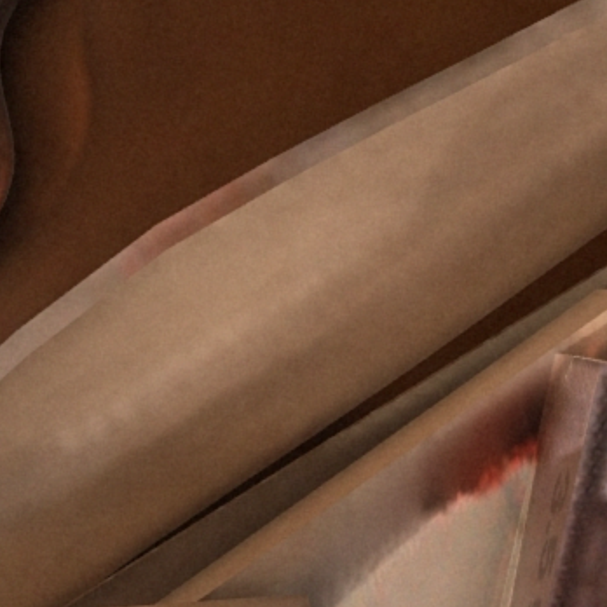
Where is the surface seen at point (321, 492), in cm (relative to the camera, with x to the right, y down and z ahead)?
(0.3, 2.7, 20.5)

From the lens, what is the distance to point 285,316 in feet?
0.54

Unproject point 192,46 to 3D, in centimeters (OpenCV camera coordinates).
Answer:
(-1.6, -3.7, 21.3)

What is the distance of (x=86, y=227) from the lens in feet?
0.70

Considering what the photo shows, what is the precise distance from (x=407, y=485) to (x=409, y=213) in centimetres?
4.7

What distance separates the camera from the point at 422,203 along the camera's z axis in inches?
6.22

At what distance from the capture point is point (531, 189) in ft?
0.60

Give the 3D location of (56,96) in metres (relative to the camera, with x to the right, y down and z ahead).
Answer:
(-0.036, -0.030, 0.212)

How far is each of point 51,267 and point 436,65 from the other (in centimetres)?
6.3

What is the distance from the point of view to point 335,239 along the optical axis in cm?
14.9

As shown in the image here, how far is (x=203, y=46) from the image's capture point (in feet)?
0.70

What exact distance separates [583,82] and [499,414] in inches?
2.10

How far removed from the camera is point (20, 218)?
21.2 centimetres

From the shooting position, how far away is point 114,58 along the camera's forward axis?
0.21 m

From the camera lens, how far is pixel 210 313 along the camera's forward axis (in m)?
0.14
